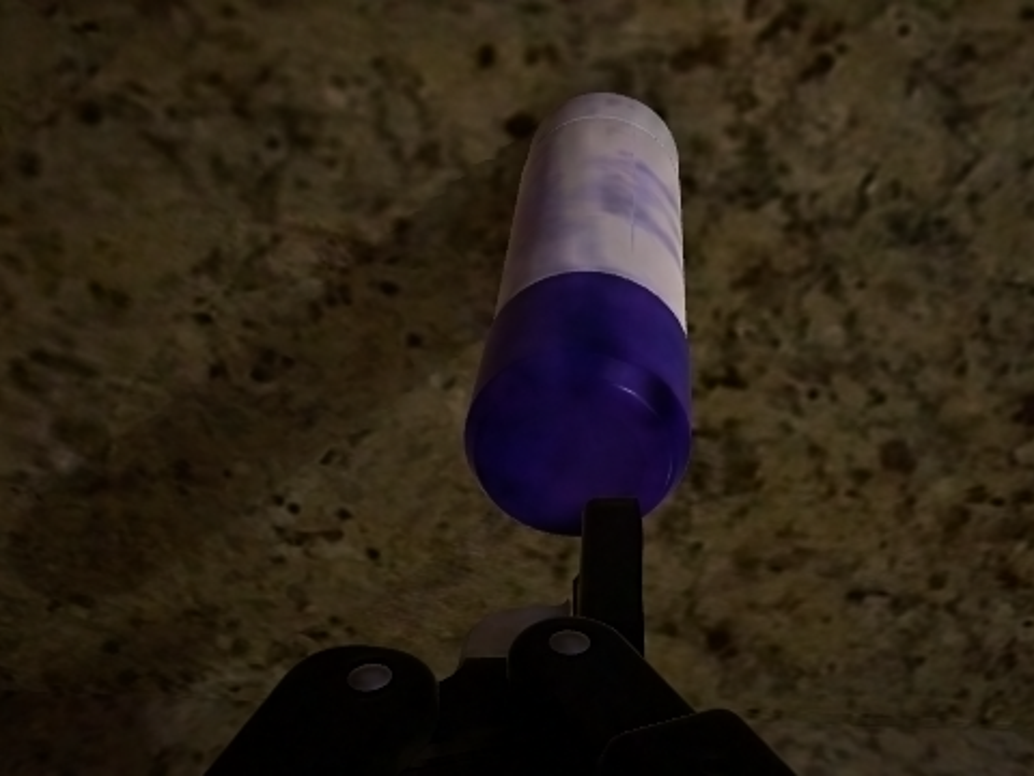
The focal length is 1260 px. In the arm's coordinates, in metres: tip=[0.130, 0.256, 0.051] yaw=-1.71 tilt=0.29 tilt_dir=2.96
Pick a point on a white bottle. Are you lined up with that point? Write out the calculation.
White bottle: pixel (623, 223)
Where the gripper would land: (771, 131)
Error right in the picture ≈ -0.033 m
Error up in the picture ≈ 0.009 m (measured parallel to the ground, though from here the point appears below the landing spot)
Picture right, in the arm's axes = (cos(yaw), sin(yaw)) = (cos(-1.71), sin(-1.71)) = (-0.139, -0.990)
Picture up, in the arm's axes = (-sin(yaw), cos(yaw)) = (0.990, -0.139)
Move = error right * picture right + error up * picture up = -0.033 * (-0.139, -0.990) + 0.009 * (0.990, -0.139) = (0.013, 0.031) m
Target = tip + move = (0.130, 0.256) + (0.013, 0.031) = (0.143, 0.287) m
Distance to move = sqrt(0.013^2 + 0.031^2) = 0.034 m
Lined up (within 0.02 m)? 0.034 >= 0.02, so no
